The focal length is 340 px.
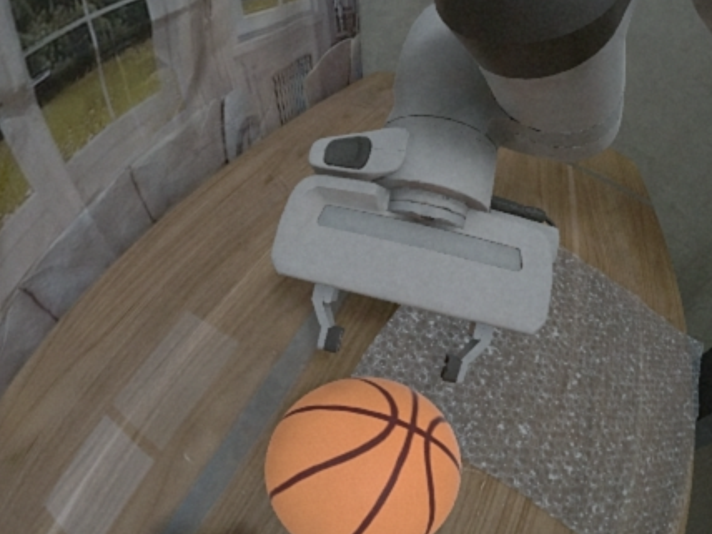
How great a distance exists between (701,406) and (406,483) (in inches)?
27.97

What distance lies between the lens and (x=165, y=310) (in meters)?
0.31

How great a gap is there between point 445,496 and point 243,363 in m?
0.20

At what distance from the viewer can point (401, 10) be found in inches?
27.19

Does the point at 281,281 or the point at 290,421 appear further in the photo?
the point at 281,281

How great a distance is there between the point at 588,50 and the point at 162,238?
0.44 m

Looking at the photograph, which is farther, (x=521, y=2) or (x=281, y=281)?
(x=281, y=281)

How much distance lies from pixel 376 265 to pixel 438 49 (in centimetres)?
16.0

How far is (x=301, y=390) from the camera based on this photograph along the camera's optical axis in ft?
0.88

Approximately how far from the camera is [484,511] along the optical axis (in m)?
0.20

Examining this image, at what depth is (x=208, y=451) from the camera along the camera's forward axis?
0.22 metres

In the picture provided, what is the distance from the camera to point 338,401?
160 mm

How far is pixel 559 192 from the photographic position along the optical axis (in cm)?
48.7

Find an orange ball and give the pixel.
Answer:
(360, 454)

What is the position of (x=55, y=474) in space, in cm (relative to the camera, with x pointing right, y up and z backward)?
(-27.5, -19.0, -17.8)

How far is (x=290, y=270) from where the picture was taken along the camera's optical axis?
0.758ft

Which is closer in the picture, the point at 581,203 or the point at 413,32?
the point at 413,32

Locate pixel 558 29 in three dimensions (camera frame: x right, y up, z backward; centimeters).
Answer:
(8.0, 9.4, -9.3)
